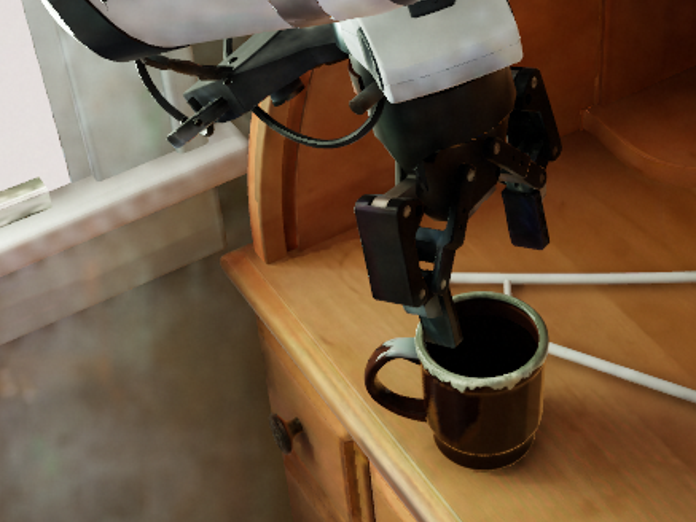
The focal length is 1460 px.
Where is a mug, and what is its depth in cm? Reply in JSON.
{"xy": [486, 366], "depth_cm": 90.2}
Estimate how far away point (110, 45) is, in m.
0.622
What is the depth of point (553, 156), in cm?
80.6
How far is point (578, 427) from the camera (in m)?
0.894
